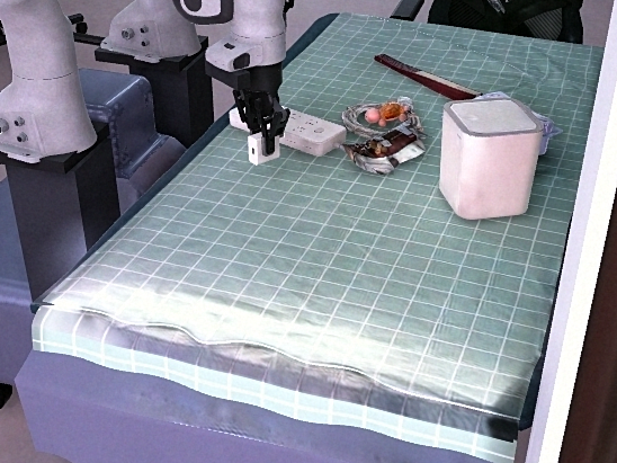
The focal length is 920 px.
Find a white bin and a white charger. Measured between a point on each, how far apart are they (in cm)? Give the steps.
White bin: at (481, 160), depth ~ 147.5 cm
White charger: at (255, 158), depth ~ 160.7 cm
Gap in the image plane ~ 37.8 cm
Depth gap = 160.7 - 147.5 = 13.2 cm
Total distance = sqrt(gap in the image plane**2 + depth gap**2) = sqrt(37.8**2 + 13.2**2) = 40.0 cm
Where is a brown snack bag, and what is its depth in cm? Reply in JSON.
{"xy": [398, 148], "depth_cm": 170.9}
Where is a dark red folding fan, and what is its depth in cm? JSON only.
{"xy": [450, 88], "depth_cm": 195.2}
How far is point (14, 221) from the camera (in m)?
2.089
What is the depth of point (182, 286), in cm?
135.6
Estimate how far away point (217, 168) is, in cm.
166.5
